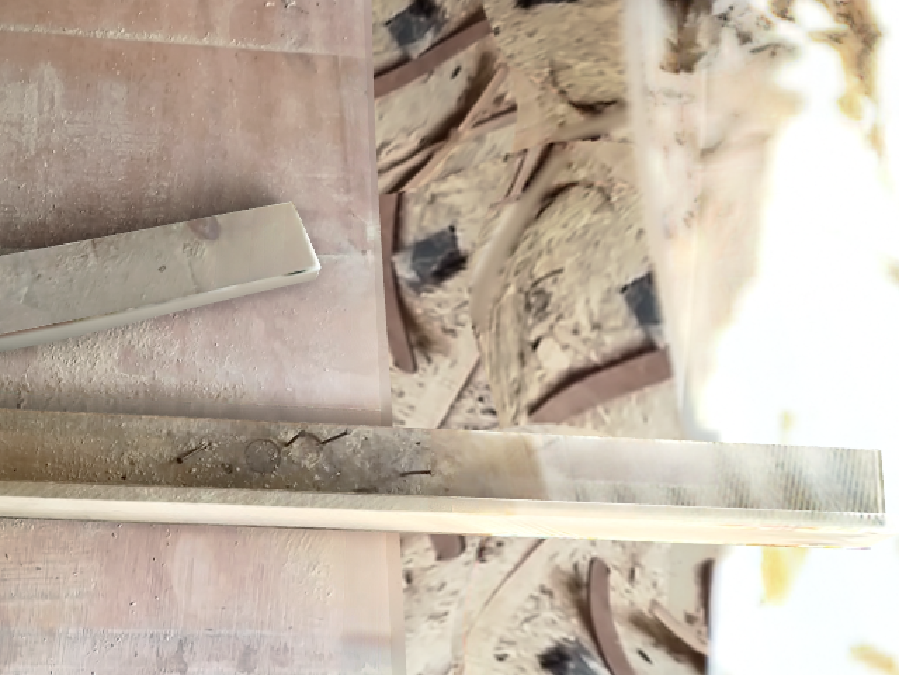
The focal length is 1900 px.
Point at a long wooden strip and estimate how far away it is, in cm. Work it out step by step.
Pixel: (121, 477)
Edge pixels: (447, 534), (451, 428)
Span in pixels = sqrt((451 - 447)**2 + (534 - 428)**2) = 106 px
Physical span ~ 7.4 cm
Distance from the camera = focal length * physical span / span in pixels = 1900 * 7.4 / 106 = 132.6 cm
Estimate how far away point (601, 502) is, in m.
1.28
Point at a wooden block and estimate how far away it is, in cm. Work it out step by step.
Pixel: (232, 256)
Edge pixels: (144, 229), (161, 314)
Span in pixels = sqrt((161 - 144)**2 + (314 - 229)**2) = 87 px
Physical span ~ 6.0 cm
Distance from the camera = focal length * physical span / span in pixels = 1900 * 6.0 / 87 = 131.0 cm
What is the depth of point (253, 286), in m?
1.33
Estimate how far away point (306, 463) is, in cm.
128.8
